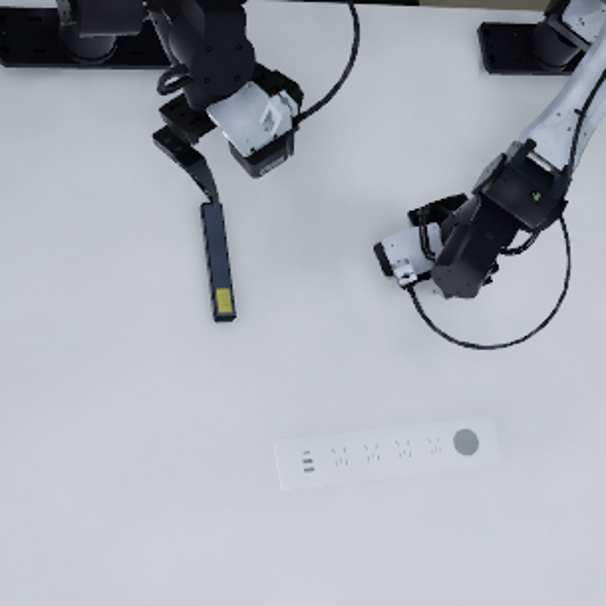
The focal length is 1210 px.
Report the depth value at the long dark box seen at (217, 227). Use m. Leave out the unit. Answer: 1.43
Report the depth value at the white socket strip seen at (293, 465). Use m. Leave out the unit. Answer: 1.38
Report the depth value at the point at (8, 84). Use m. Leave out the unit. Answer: 1.42
